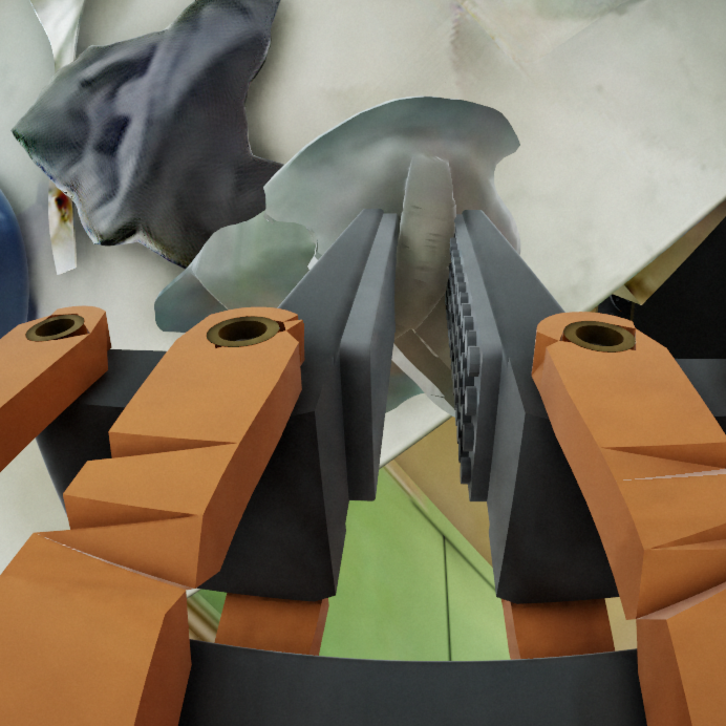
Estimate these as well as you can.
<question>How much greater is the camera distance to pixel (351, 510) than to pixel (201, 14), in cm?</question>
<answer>approximately 59.9 cm</answer>
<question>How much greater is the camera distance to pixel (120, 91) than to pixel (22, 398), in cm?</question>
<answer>approximately 16.2 cm</answer>
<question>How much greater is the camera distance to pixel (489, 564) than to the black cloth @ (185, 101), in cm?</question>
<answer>approximately 94.8 cm</answer>
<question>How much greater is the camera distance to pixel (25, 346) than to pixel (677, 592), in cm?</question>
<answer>approximately 2.1 cm</answer>
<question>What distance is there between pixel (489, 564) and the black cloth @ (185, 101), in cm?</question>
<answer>approximately 115.5 cm</answer>
